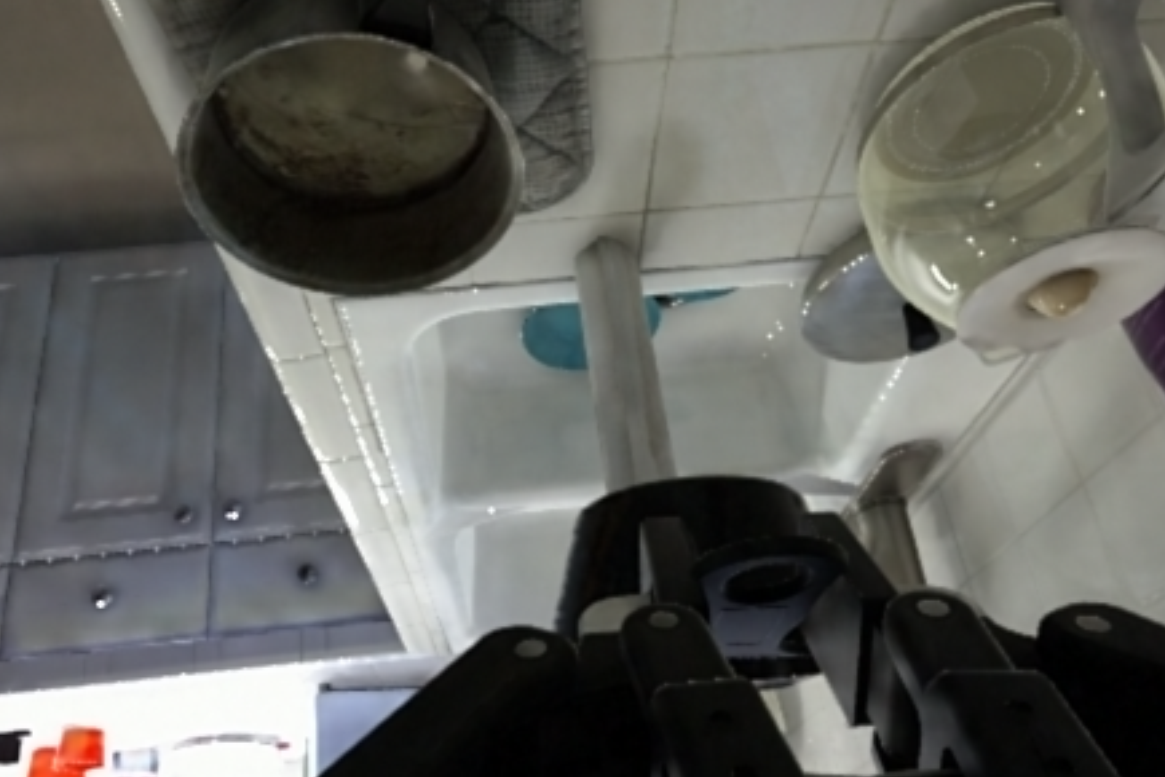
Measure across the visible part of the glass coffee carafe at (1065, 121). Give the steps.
Physical size ≈ 15.7 cm
Edge pixels: (999, 10), (1164, 286)
Apparent size = sqrt((1164 - 999)^2 + (286 - 10)^2) = 322 px
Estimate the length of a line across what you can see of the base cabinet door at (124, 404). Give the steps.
Physical size ≈ 30.9 cm
Edge pixels: (37, 400), (219, 409)
Apparent size = sqrt((219 - 37)^2 + (409 - 400)^2) = 182 px
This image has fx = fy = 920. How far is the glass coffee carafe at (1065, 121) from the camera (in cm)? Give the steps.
Depth = focal length * physical size / apparent size = 920 * 15.7 / 322 = 44.9 cm
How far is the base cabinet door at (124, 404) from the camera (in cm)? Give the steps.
Depth = focal length * physical size / apparent size = 920 * 30.9 / 182 = 156.2 cm
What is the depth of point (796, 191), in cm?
57.4
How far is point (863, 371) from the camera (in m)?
0.855
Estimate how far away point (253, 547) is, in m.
1.437
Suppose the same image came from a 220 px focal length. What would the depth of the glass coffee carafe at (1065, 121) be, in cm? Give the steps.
Depth = focal length * physical size / apparent size = 220 * 15.7 / 322 = 10.7 cm
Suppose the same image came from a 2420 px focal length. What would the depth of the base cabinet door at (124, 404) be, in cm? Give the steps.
Depth = focal length * physical size / apparent size = 2420 * 30.9 / 182 = 410.9 cm
